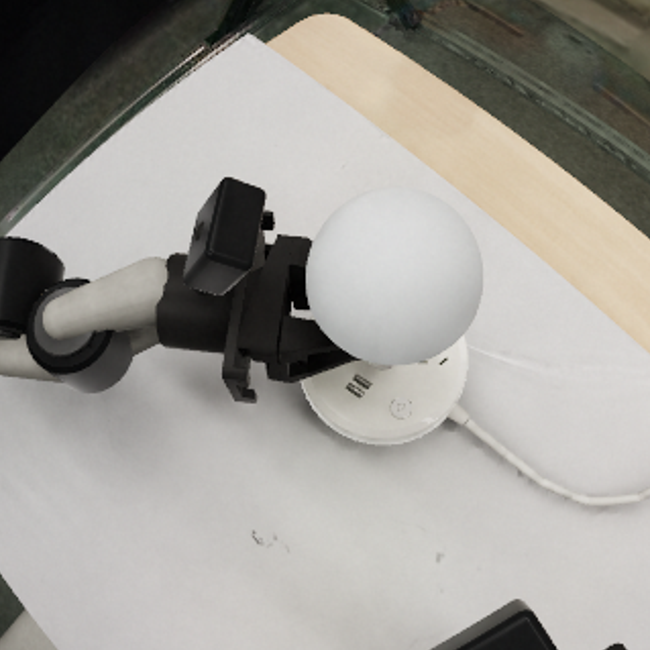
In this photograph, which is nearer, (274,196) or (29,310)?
(29,310)

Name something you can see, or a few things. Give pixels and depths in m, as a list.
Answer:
- white desk lamp (382, 249): 0.254 m
- white lamp power cord (528, 473): 0.403 m

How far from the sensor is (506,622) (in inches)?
6.92

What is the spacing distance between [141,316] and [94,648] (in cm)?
26.6

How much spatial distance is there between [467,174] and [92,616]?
0.485m

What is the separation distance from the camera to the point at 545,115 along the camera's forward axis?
4.167 ft

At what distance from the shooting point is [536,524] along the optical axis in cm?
40.0

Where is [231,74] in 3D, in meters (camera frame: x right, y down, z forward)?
(-0.100, -0.246, 0.571)

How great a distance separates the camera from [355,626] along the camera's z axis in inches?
15.37

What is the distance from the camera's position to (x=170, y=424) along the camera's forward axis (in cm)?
45.5

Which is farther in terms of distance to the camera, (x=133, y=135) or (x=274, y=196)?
(x=133, y=135)

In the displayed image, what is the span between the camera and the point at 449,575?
39.5 centimetres

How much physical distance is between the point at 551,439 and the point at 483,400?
58 mm

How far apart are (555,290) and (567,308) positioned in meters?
0.018

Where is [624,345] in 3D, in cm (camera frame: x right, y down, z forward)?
(23.4, 1.5, 43.8)

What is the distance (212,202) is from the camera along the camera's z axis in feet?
0.887

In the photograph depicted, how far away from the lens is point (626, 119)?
4.104ft
